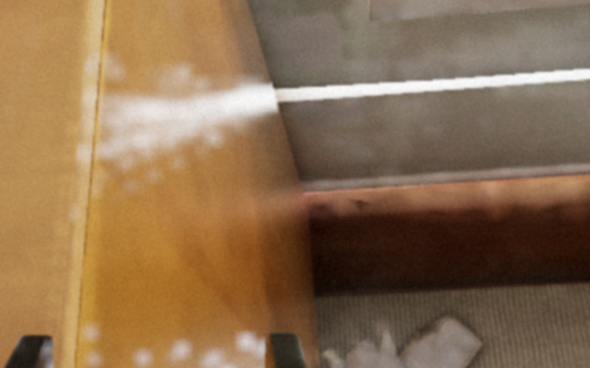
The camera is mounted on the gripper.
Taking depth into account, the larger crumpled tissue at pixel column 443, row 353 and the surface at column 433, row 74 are 334 millimeters apart.
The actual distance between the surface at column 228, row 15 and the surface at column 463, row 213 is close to 587 millimeters.
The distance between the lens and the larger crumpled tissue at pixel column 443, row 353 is 1023 millimeters.
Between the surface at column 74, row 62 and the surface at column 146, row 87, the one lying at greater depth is the surface at column 146, row 87.
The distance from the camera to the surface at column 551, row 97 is 997 millimeters.
